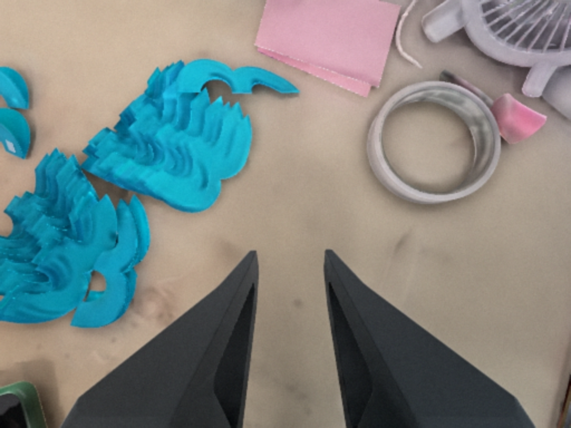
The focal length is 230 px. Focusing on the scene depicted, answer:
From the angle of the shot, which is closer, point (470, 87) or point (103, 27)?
point (470, 87)

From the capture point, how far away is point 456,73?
20.1 centimetres

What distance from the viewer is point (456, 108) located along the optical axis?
0.621 ft

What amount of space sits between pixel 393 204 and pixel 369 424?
0.509 ft

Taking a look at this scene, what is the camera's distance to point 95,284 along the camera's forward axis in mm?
181

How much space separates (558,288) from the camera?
17.6cm

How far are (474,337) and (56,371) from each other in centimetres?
30.8

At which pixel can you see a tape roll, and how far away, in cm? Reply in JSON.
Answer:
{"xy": [456, 94], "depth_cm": 17.8}

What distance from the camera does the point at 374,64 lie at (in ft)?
0.651

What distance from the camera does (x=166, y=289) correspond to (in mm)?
179

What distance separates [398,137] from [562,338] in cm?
18.9

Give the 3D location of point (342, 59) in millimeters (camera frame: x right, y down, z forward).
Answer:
(49, -131, 199)

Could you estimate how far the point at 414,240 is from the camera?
182 millimetres

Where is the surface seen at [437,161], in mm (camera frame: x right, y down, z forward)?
(123, -43, 190)

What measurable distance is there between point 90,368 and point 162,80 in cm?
22.8

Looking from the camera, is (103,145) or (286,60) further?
(286,60)

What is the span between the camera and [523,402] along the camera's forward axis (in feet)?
0.543

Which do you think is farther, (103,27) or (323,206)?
(103,27)
